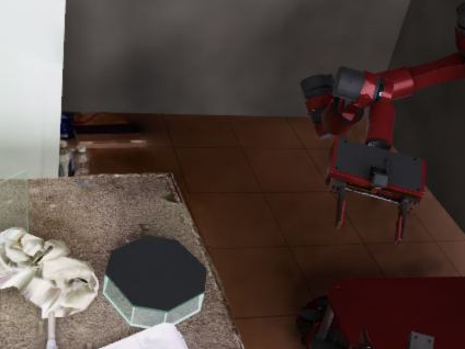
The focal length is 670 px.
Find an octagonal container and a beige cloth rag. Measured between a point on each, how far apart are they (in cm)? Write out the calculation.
Octagonal container: pixel (140, 263), depth ~ 100.0 cm
Beige cloth rag: pixel (63, 289), depth ~ 94.8 cm
Difference across the image ~ 10.9 cm
Depth difference = 100.0 - 94.8 = 5.2 cm
Total distance = sqrt(difference across the image**2 + depth difference**2) = sqrt(10.9**2 + 5.2**2) = 12.1 cm
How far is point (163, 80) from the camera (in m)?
2.817
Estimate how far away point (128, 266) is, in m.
0.992
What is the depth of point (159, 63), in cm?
277.1
